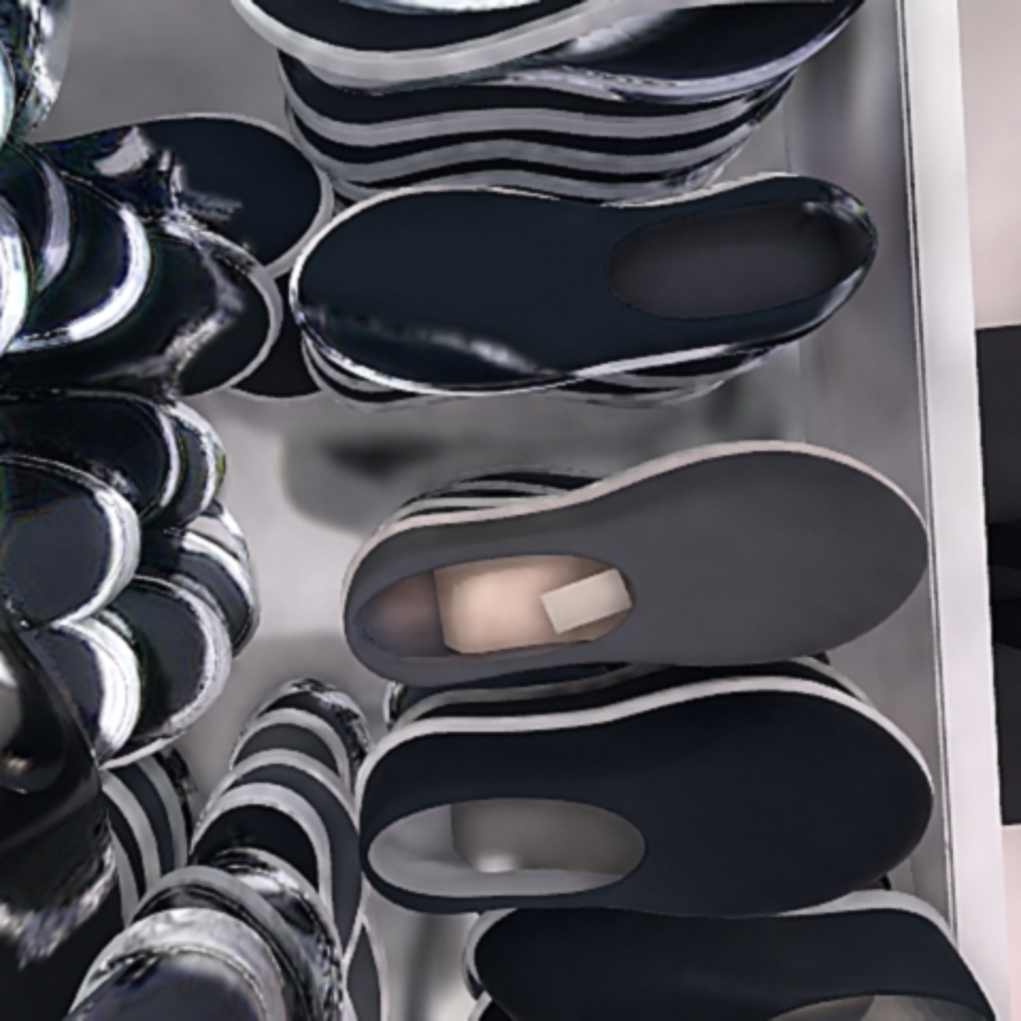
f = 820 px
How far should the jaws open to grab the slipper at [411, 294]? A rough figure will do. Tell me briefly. I'd put it at 7 centimeters.
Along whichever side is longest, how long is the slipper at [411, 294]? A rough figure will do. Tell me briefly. 23 centimeters, roughly.
